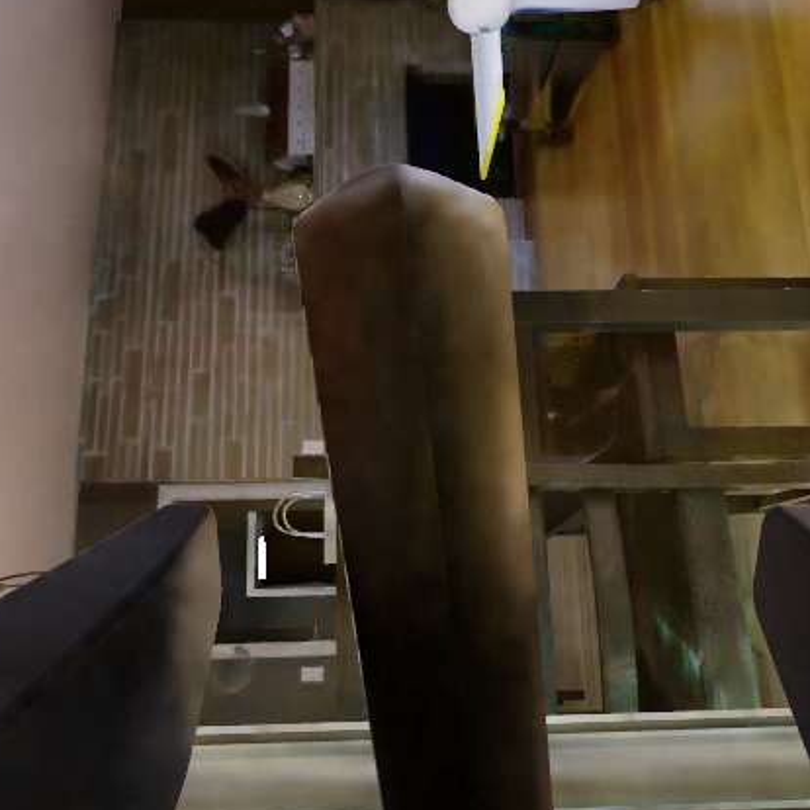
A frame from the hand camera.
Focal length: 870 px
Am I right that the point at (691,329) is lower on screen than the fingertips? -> no
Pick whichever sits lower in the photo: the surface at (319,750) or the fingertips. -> the surface at (319,750)
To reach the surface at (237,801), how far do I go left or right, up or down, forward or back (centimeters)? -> left by 3.0, down by 5.2 and forward by 2.3
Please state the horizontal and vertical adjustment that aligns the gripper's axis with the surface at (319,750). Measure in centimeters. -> left by 2.0 and down by 5.0
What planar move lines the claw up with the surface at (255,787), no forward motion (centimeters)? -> left by 2.8 and down by 5.1
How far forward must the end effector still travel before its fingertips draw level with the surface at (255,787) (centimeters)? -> 2.4
